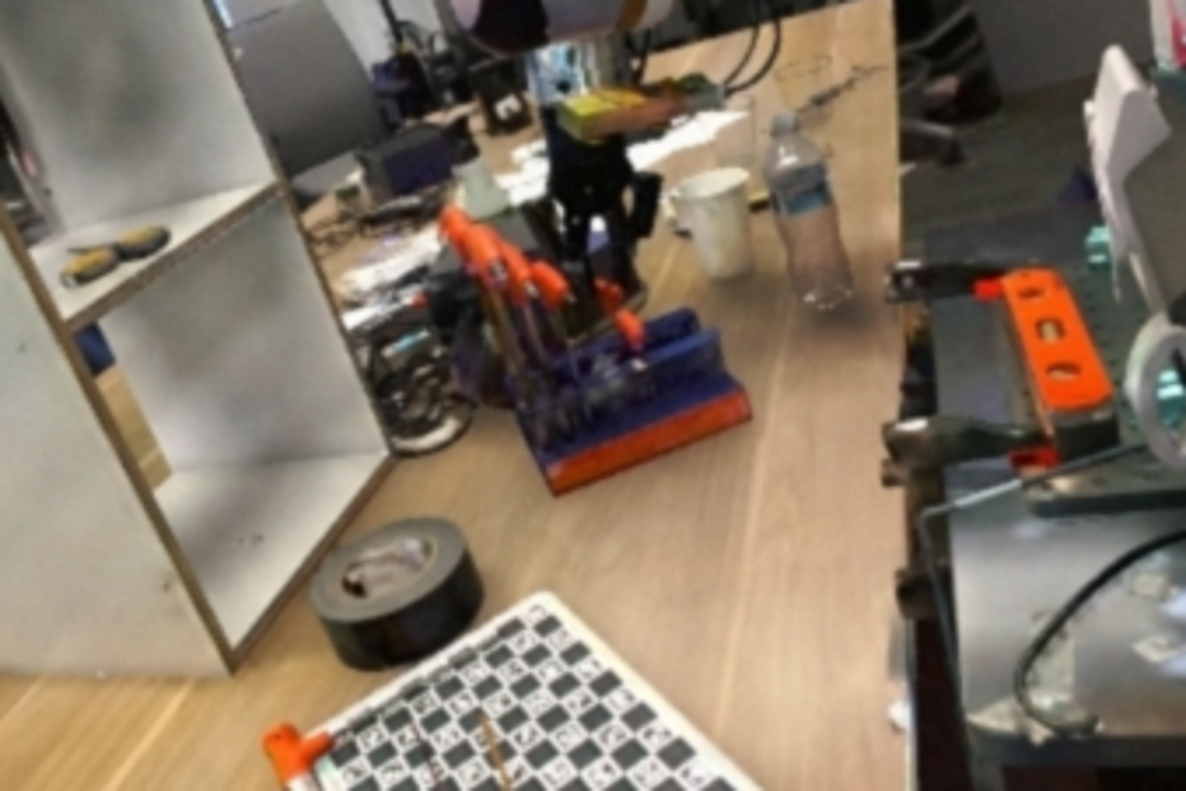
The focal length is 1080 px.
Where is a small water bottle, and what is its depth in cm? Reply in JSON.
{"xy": [827, 285], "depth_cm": 110.3}
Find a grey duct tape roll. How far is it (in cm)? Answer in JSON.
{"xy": [390, 586], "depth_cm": 89.2}
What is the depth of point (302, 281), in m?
1.039
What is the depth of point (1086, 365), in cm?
63.8
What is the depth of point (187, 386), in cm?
115.8
